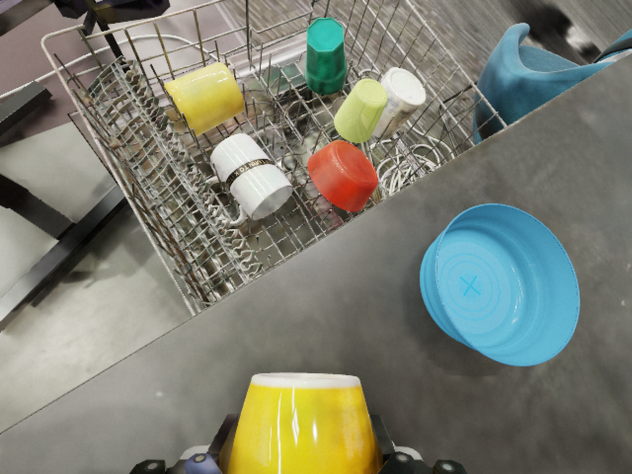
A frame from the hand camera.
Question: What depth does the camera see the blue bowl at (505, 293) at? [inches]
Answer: Roughly 10.7 inches.

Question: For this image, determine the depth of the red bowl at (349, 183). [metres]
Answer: Roughly 0.440 metres.

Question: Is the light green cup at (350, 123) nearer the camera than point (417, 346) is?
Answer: No.

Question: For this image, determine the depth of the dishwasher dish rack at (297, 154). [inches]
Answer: Roughly 22.3 inches.

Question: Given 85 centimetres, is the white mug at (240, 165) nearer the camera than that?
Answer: Yes.

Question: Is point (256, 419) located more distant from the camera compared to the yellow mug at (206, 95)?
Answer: No.

